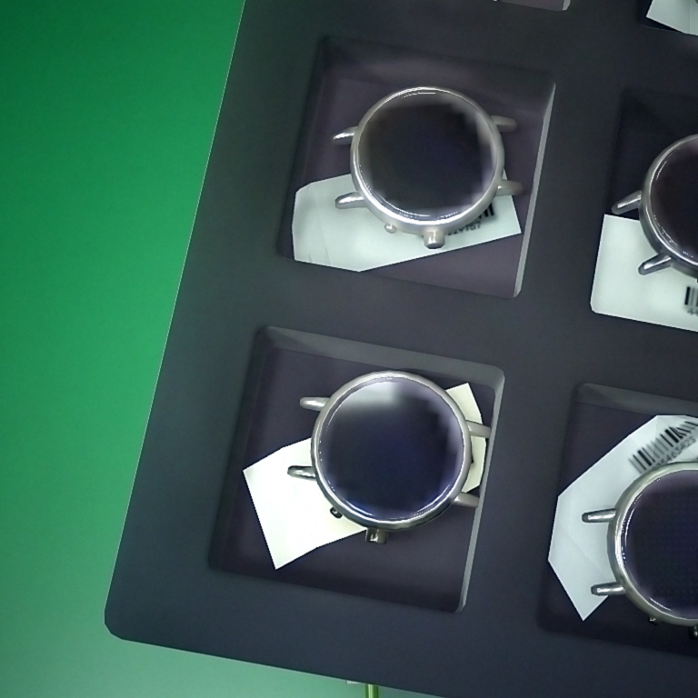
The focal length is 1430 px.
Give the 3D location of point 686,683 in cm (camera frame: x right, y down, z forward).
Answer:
(7.7, 7.6, 32.7)

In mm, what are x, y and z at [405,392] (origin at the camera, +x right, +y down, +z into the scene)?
(14, 11, 356)

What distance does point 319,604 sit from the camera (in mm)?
332

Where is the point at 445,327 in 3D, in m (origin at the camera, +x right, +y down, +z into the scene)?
(0.023, -0.005, 0.345)

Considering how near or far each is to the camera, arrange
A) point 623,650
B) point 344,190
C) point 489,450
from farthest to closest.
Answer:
point 344,190, point 489,450, point 623,650

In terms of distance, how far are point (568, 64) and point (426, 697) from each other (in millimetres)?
163

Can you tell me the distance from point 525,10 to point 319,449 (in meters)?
0.122

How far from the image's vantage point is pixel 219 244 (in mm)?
350

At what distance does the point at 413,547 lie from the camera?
1.184 ft

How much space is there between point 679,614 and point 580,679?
34 millimetres

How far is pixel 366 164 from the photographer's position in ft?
1.207

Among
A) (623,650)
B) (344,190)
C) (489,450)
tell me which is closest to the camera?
(623,650)

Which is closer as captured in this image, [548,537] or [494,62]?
[548,537]

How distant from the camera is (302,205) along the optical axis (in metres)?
0.377

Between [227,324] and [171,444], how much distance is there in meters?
0.032

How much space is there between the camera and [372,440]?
353mm

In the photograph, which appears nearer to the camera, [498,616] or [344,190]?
[498,616]

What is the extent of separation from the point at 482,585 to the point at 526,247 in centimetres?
8.4

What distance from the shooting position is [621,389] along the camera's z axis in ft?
1.125

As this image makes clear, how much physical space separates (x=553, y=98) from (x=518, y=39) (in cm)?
1.7

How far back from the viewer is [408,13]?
0.362 metres

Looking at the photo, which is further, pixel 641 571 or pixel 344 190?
pixel 344 190

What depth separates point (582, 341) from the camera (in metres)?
0.344
